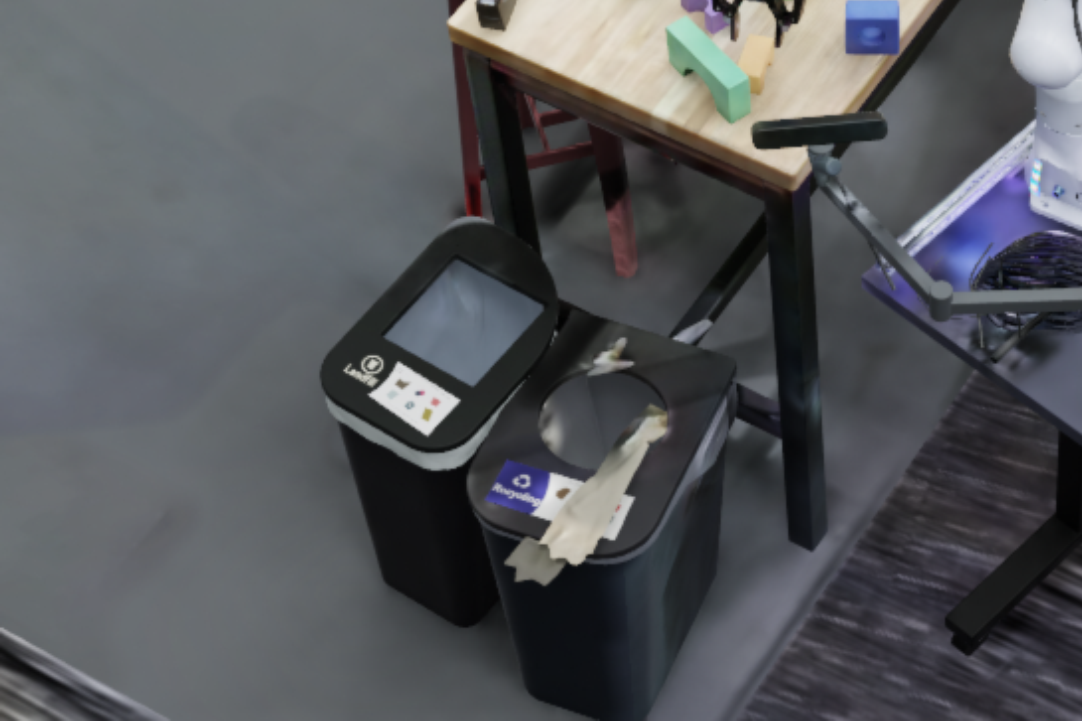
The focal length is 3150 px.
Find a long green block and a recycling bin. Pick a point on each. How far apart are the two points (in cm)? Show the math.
Long green block: pixel (729, 100), depth ≈ 442.7 cm
Recycling bin: pixel (622, 571), depth ≈ 464.8 cm
Offset across the image ≈ 70.0 cm
Depth offset = 464.8 − 442.7 = 22.1 cm
Straight-line distance = √(offset across the image² + depth offset²) = √(70.0² + 22.1²) = 73.4 cm
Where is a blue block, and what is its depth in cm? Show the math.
Pixel: (864, 34)
Opposite edges: (845, 27), (899, 27)
Size in the image = 899 − 845 = 54 px
Physical size ≈ 7.6 cm
Depth = focal length × physical size ÷ size in the image = 3150 × 7.6 ÷ 54 = 443.3 cm
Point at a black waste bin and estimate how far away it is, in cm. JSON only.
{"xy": [384, 396], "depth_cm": 479.0}
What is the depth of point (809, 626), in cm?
508.7
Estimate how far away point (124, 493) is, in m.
5.360
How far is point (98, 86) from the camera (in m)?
5.962
